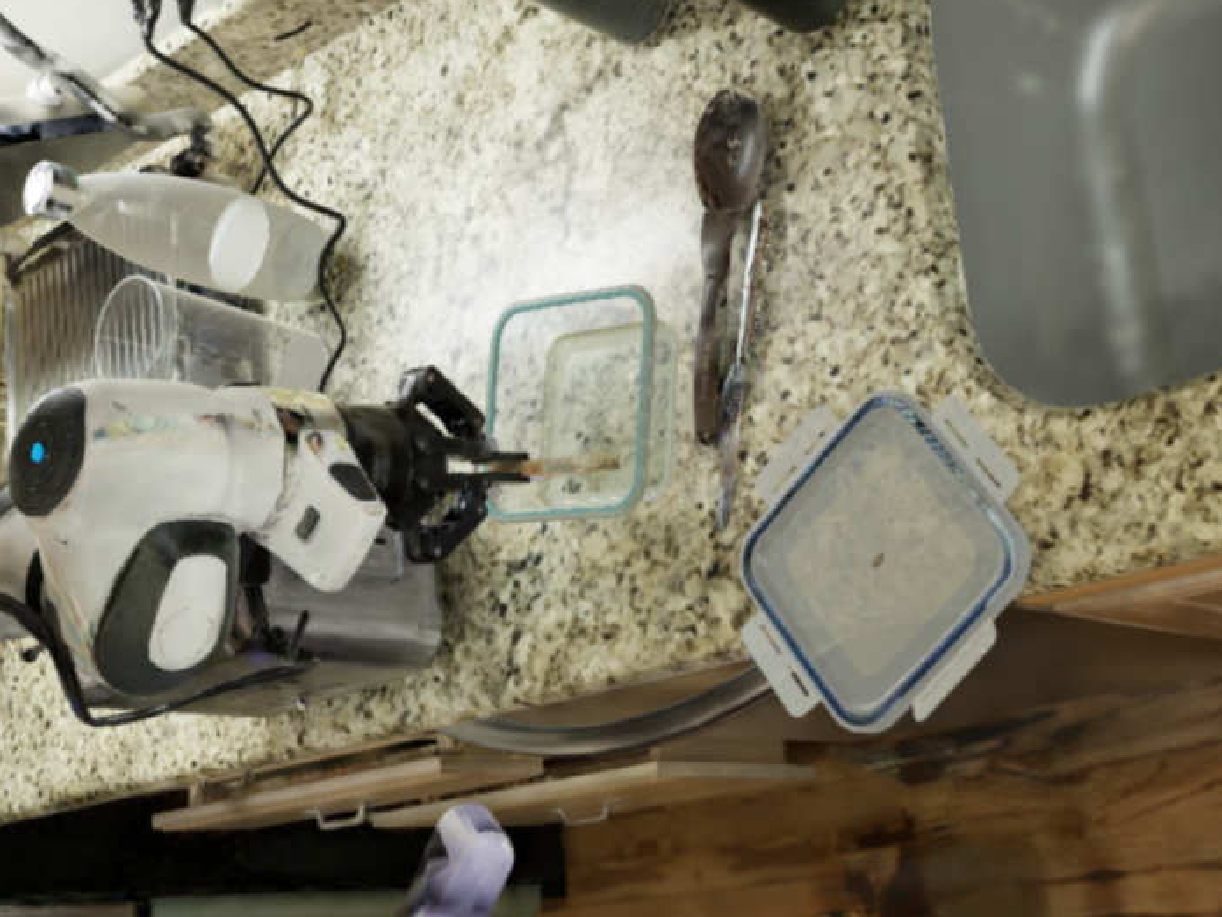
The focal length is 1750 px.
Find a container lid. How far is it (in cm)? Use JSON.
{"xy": [805, 605], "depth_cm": 115.4}
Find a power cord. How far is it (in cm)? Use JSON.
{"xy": [146, 37], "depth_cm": 144.2}
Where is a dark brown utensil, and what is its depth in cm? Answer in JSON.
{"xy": [734, 146], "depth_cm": 125.0}
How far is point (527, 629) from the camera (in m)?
1.323
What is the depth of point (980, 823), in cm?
208.3
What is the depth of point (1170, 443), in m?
1.006
